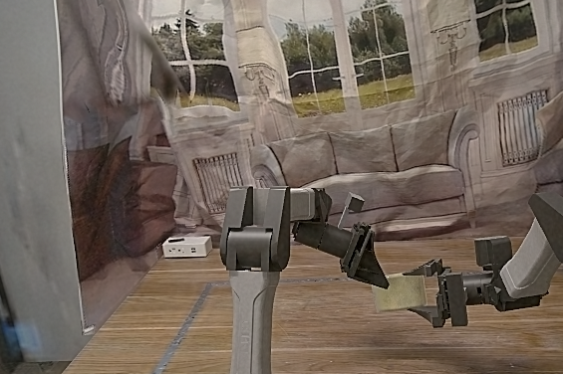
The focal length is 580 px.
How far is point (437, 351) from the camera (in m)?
1.209
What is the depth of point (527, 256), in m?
0.879
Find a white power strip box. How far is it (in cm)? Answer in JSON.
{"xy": [172, 250], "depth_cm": 181.8}
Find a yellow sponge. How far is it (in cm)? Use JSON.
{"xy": [411, 287], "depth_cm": 114.5}
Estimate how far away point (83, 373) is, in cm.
124.6
